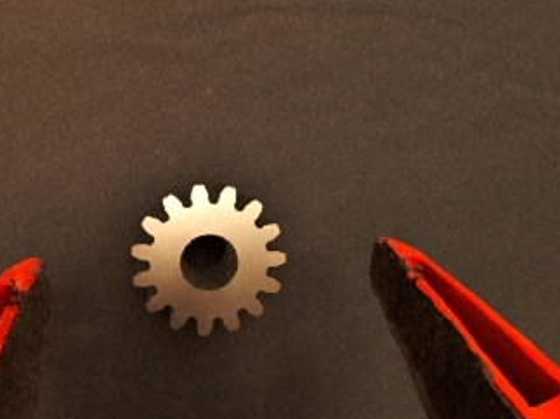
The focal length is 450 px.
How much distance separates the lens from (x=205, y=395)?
0.148 m

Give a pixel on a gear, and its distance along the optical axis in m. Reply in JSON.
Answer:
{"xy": [221, 281], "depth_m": 0.124}

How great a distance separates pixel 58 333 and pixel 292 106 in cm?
10.9

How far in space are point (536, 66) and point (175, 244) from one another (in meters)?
0.167

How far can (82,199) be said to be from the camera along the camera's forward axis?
0.132 meters

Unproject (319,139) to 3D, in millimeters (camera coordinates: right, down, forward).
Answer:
(14, -23, 149)

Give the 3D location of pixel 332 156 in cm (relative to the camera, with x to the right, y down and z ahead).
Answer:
(1.8, -1.8, 15.0)

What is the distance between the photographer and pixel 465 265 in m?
0.168

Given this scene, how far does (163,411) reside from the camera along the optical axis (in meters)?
0.145

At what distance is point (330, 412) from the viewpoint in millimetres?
160

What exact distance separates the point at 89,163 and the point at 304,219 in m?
0.072

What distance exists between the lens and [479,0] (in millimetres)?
161

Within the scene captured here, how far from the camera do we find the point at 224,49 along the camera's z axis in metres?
0.139

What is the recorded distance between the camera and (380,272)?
0.334 ft
